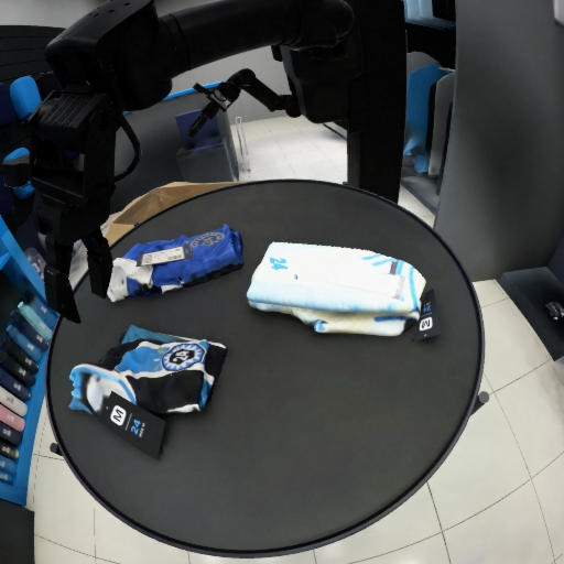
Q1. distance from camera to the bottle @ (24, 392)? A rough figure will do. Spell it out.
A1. Thirty-eight inches.

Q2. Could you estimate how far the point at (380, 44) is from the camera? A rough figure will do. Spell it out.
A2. Twenty-four inches.

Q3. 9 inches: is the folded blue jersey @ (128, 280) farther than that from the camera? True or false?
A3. True.

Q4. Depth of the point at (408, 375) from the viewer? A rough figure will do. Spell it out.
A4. Twelve inches.

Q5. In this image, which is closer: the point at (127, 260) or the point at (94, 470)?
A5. The point at (94, 470).

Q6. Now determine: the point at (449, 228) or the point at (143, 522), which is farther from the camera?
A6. The point at (449, 228).

